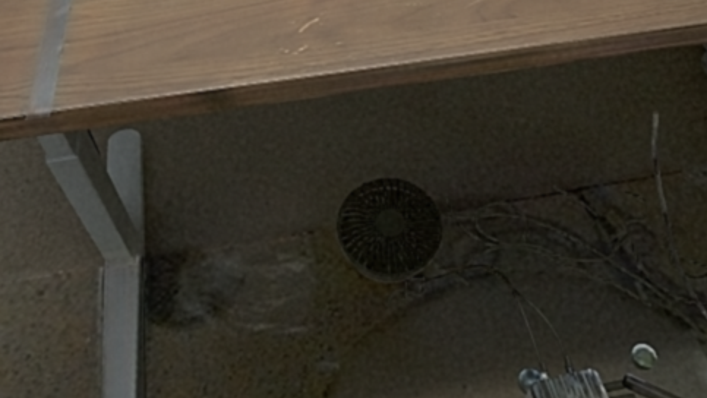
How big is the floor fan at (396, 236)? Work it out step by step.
Actual size ≈ 21.1 cm
Opposite edges: (352, 191), (426, 266)
Apparent size = sqrt((426 - 352)^2 + (266 - 191)^2) = 105 px
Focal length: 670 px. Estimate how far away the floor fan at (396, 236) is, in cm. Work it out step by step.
Depth = focal length * actual size / apparent size = 670 * 21.1 / 105 = 134.6 cm
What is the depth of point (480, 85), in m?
1.648
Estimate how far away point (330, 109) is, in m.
1.598
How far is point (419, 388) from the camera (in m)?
1.176
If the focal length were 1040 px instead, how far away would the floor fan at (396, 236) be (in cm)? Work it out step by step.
Depth = focal length * actual size / apparent size = 1040 * 21.1 / 105 = 209.0 cm
